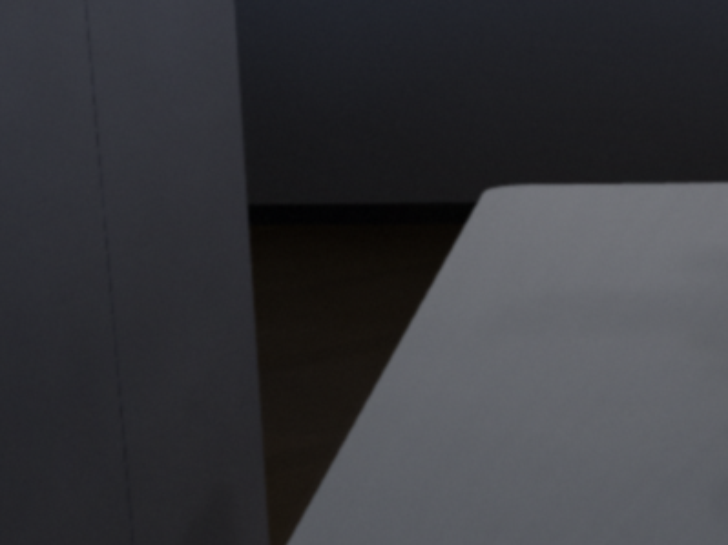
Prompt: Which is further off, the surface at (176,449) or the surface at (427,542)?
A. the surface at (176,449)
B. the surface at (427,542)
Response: A.

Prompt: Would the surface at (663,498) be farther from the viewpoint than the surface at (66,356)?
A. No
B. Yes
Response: A.

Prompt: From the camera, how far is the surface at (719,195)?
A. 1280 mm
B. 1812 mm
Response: A.

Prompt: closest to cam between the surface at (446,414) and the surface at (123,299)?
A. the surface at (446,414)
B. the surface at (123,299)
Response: A.

